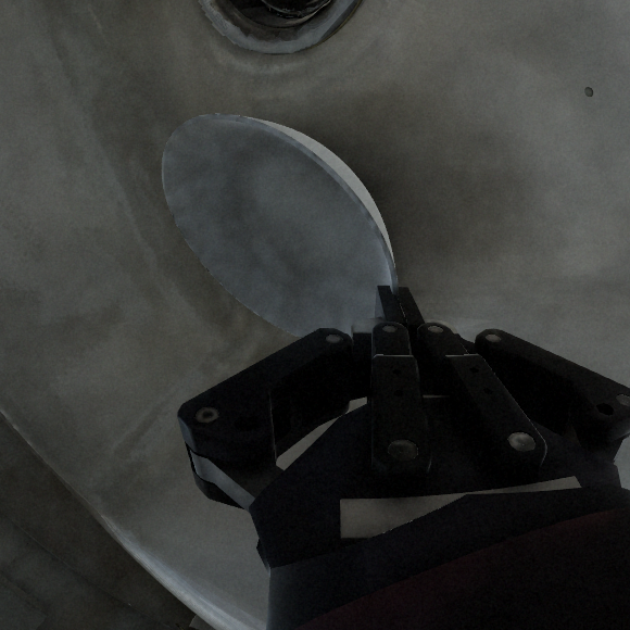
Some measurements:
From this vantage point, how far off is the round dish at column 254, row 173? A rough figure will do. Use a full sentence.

The round dish at column 254, row 173 is at a depth of 20 cm.

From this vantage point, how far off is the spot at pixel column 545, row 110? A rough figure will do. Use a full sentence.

The spot at pixel column 545, row 110 is at a depth of 13 cm.

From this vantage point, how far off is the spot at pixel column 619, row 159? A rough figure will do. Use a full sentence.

The spot at pixel column 619, row 159 is at a depth of 12 cm.

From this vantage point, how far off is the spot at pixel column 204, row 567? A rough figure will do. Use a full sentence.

The spot at pixel column 204, row 567 is at a depth of 19 cm.

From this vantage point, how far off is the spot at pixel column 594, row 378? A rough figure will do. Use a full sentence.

The spot at pixel column 594, row 378 is at a depth of 10 cm.

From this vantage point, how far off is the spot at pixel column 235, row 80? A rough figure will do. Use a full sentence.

The spot at pixel column 235, row 80 is at a depth of 20 cm.

